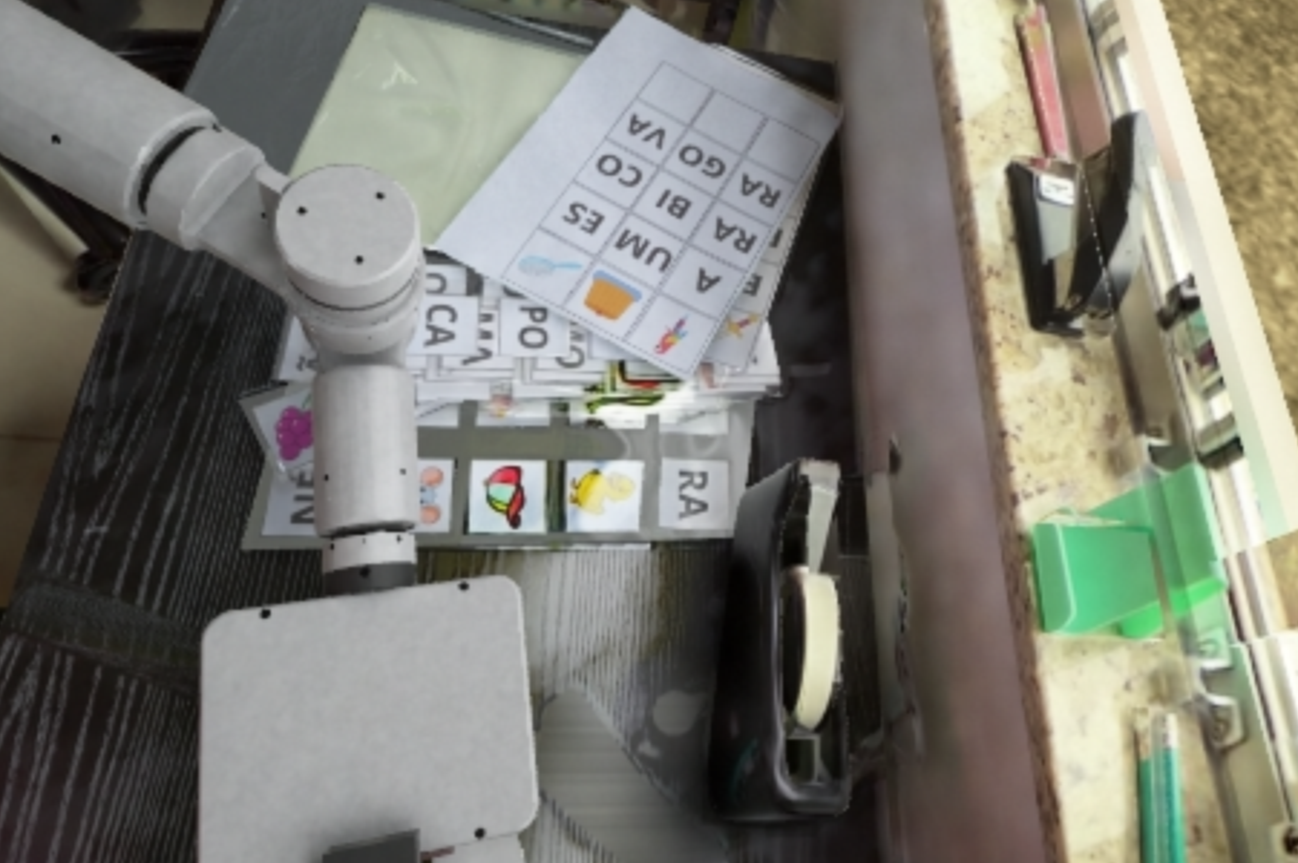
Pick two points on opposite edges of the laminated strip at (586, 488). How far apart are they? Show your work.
True span ≈ 8.9 cm
Endpoints: (585, 546), (588, 417)
Apparent span = √((588 - 585)² + (546 - 417)²) = 129 px
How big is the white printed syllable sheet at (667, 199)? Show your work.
True span ≈ 20.9 cm
Endpoints: (535, 122), (762, 255)
Apparent span = √((762 - 535)² + (255 - 122)²) = 263 px
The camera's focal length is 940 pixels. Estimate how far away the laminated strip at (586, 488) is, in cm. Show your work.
Distance from the camera = focal length · true span / apparent span = 940 · 8.9 / 129 = 64.9 cm
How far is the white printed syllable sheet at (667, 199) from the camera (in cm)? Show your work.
Distance from the camera = focal length · true span / apparent span = 940 · 20.9 / 263 = 74.7 cm
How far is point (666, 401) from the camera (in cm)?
67.1
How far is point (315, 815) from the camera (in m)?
0.450
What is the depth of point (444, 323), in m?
0.662
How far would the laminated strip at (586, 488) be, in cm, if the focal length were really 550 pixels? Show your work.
Distance from the camera = focal length · true span / apparent span = 550 · 8.9 / 129 = 37.9 cm
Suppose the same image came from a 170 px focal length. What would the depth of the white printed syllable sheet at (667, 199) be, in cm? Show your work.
Distance from the camera = focal length · true span / apparent span = 170 · 20.9 / 263 = 13.5 cm
